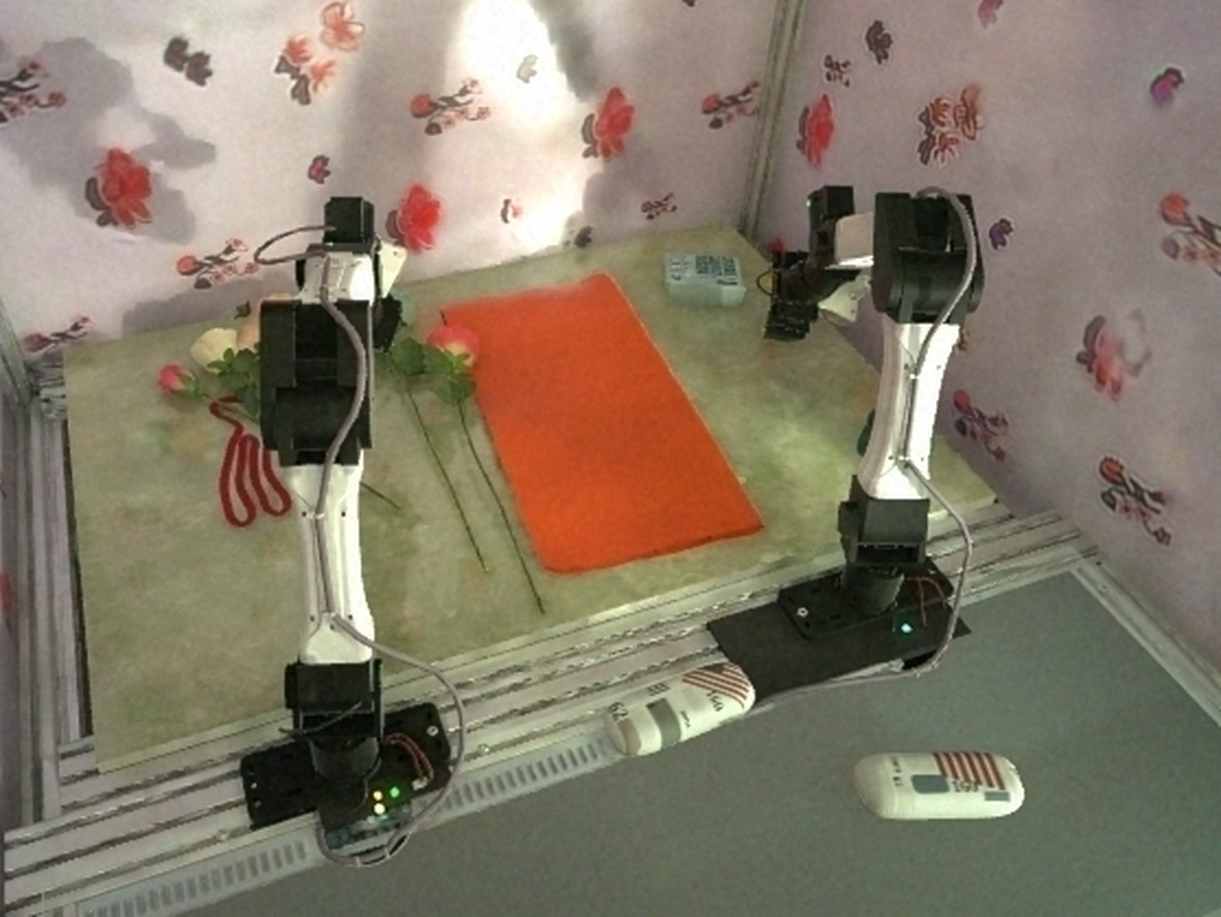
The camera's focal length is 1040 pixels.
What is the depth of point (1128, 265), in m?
1.149
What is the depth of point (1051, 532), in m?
1.288
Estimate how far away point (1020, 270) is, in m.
1.296
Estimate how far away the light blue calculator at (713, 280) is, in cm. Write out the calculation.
Actual size ≈ 12.5 cm
Endpoints: (665, 280), (741, 280)
Apparent size = 741 − 665 = 76 px
Depth = focal length × actual size / apparent size = 1040 × 12.5 / 76 = 171.1 cm
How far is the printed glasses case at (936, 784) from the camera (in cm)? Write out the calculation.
Actual size ≈ 15.8 cm
Endpoints: (853, 784), (1021, 784)
Apparent size = 1021 − 853 = 168 px
Depth = focal length × actual size / apparent size = 1040 × 15.8 / 168 = 97.8 cm
